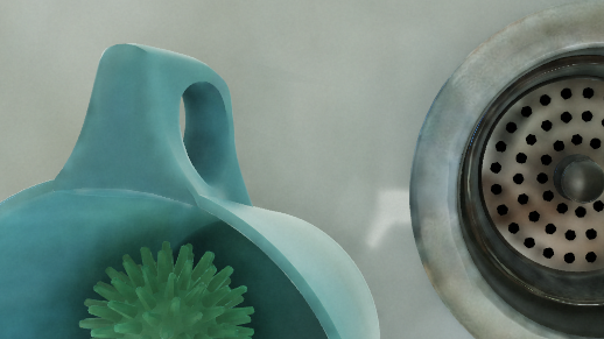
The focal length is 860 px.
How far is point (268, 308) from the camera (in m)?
0.217
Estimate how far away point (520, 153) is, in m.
0.298
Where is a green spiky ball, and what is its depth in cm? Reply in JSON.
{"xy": [185, 330], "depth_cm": 19.4}
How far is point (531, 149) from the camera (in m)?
0.298
